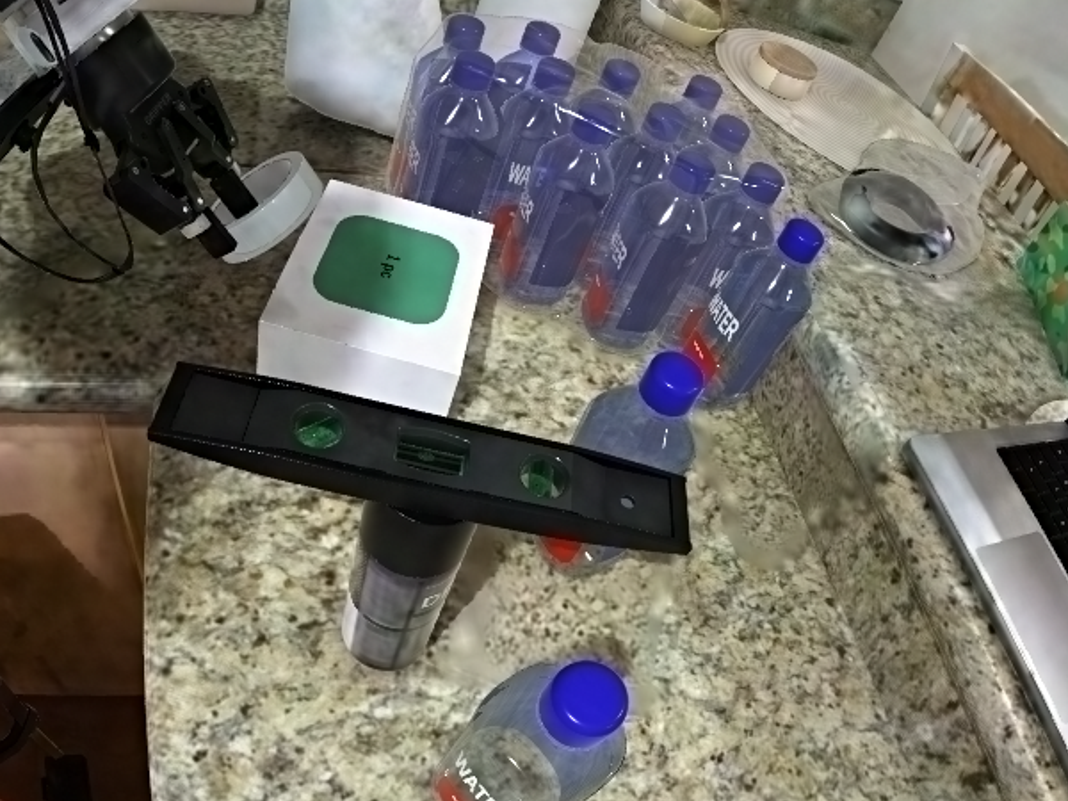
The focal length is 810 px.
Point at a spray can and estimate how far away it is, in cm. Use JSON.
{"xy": [385, 623], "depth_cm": 38.1}
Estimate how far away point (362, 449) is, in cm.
30.4
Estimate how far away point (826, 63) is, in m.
1.028
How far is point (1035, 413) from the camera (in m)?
0.638
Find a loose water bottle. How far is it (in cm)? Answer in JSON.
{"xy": [515, 782], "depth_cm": 29.5}
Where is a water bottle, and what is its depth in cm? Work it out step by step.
Pixel: (743, 317)
Endpoints: (708, 305), (777, 350)
Size in the image = sqrt((777 - 708)^2 + (350 - 305)^2) = 82 px
Physical size: about 6.4 cm
Depth = focal length * physical size / size in the image = 810 * 6.4 / 82 = 63.2 cm
